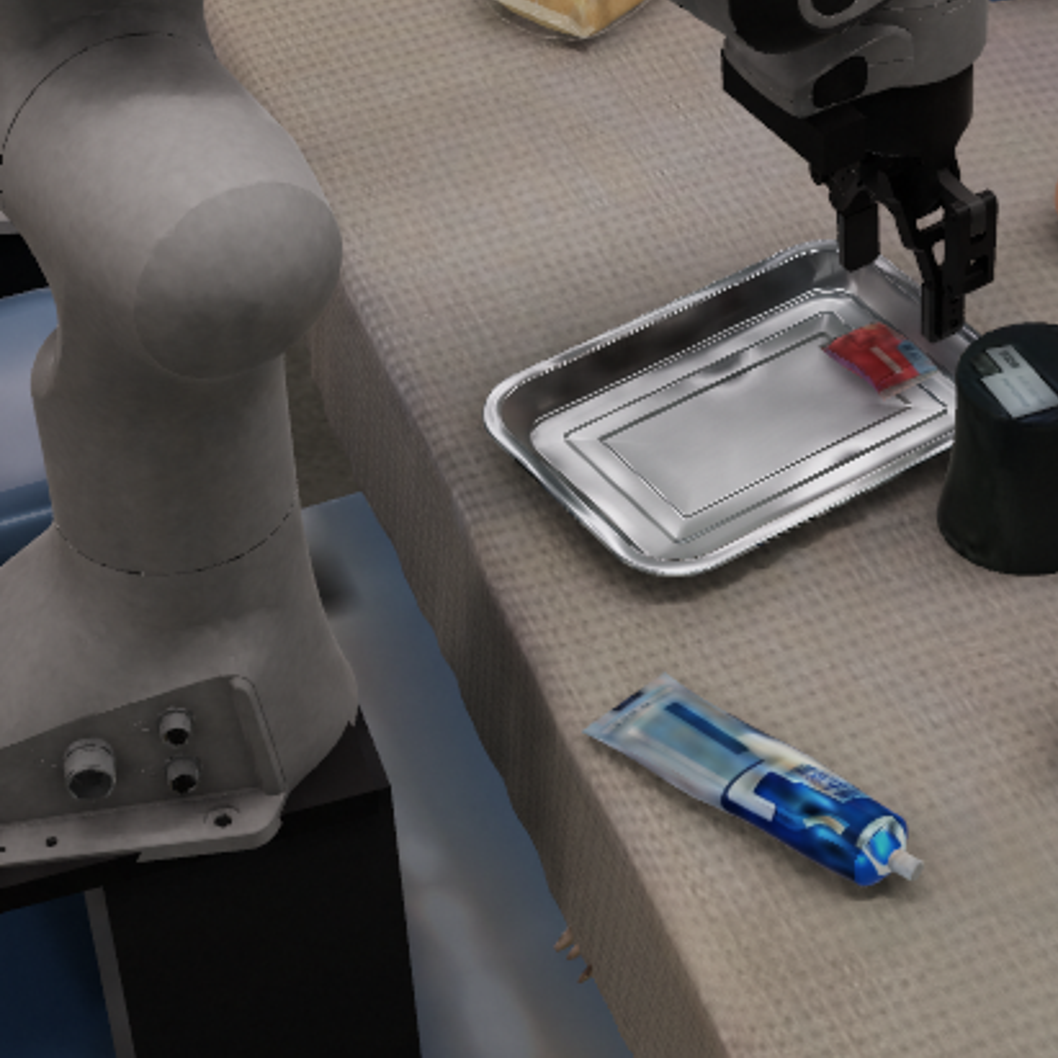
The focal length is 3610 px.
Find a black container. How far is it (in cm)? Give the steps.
Position in the image: (1025, 480)
Opposite edges: (1023, 576), (1032, 322)
Size in the image = √((1032 − 1023)² + (576 − 322)²) = 254 px
Physical size ≈ 12.8 cm
Distance from the camera = focal length × physical size / size in the image = 3610 × 12.8 / 254 = 181.9 cm
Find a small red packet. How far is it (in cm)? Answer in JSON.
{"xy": [886, 366], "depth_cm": 192.1}
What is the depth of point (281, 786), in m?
1.677
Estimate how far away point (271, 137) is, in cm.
145.5
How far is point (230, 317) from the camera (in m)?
1.429
